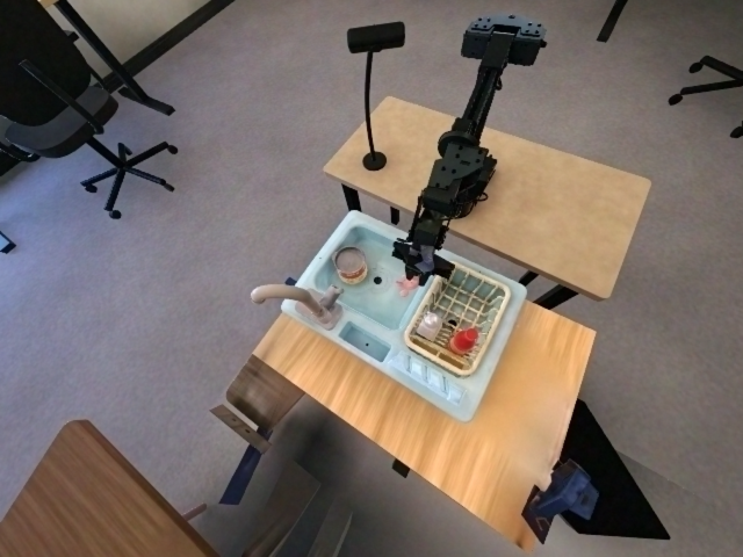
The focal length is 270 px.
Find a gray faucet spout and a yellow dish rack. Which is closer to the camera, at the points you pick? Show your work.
Gray faucet spout: pixel (266, 291), depth ≈ 35.8 cm
Yellow dish rack: pixel (442, 355), depth ≈ 49.0 cm
Comparison: 35.8 < 49.0
Answer: gray faucet spout
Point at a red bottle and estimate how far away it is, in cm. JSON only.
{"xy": [462, 339], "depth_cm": 41.6}
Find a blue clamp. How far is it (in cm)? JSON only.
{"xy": [560, 499], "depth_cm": 37.8}
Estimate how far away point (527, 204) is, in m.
0.690
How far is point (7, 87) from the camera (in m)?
1.095
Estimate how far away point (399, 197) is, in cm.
73.8
